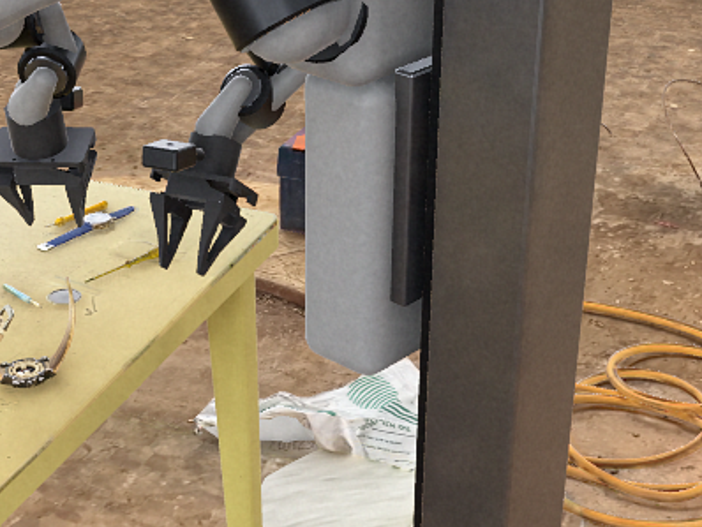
**distance from the surface at <496, 230> to the surface at <288, 439>? Round it.**
1.4 m

**The surface at <560, 115> — depth? Round it.**
1.2 m

**Ranking the surface at <288, 439> and the surface at <498, 293> by distance from the camera, which comes out farther?**
the surface at <288, 439>

**I need to know which of the surface at <196, 460> and the surface at <431, 231> is farther from the camera.**
the surface at <196, 460>

